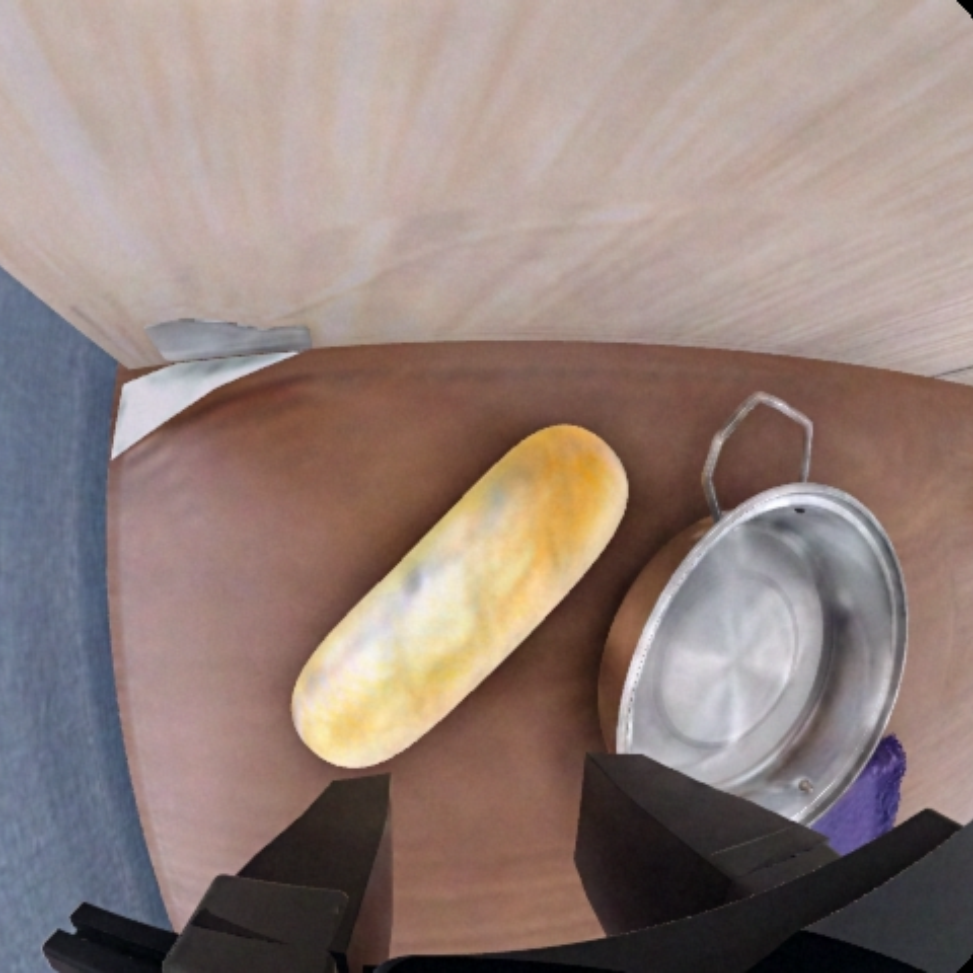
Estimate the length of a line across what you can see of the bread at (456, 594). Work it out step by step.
True size ~ 3.2 cm
Opposite edges: (411, 549), (512, 650)
Size in pixels = sqrt((512 - 411)**2 + (650 - 549)**2) = 143 px
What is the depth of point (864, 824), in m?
0.106
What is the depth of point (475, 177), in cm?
6.2
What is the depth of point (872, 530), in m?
0.097
